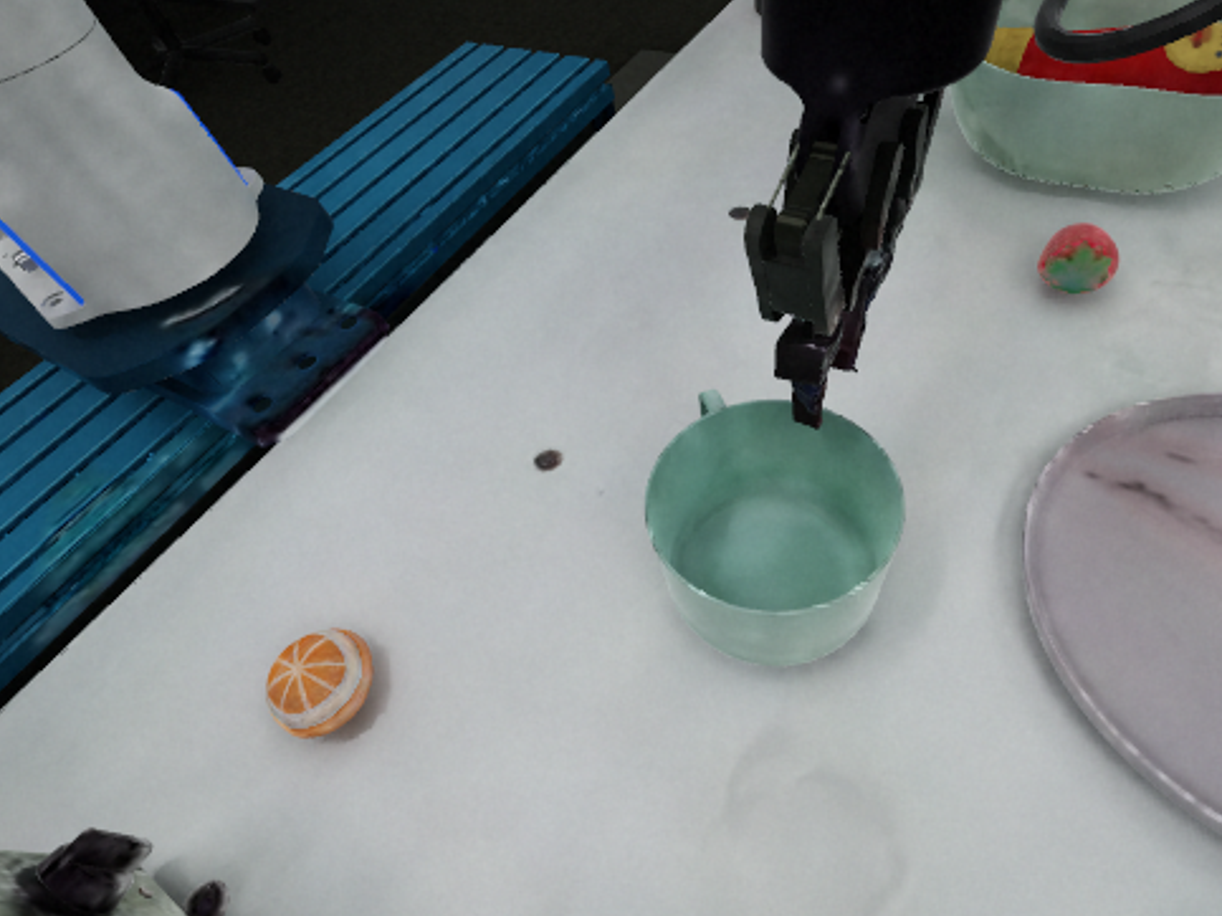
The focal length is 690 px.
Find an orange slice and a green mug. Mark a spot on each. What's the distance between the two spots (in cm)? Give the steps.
Orange slice: pixel (314, 694), depth ≈ 37.0 cm
Green mug: pixel (765, 563), depth ≈ 41.0 cm
Offset in the image plane ≈ 25.7 cm
Depth offset = 41.0 − 37.0 = 4.0 cm
Total distance = √(offset in the image plane² + depth offset²) = √(25.7² + 4.0²) = 26.0 cm
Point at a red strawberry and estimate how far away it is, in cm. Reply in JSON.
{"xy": [1081, 266], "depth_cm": 47.5}
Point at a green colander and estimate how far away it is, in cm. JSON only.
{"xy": [1061, 142], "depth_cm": 52.4}
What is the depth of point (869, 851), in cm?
32.2
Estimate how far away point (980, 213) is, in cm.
57.4
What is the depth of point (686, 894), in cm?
32.2
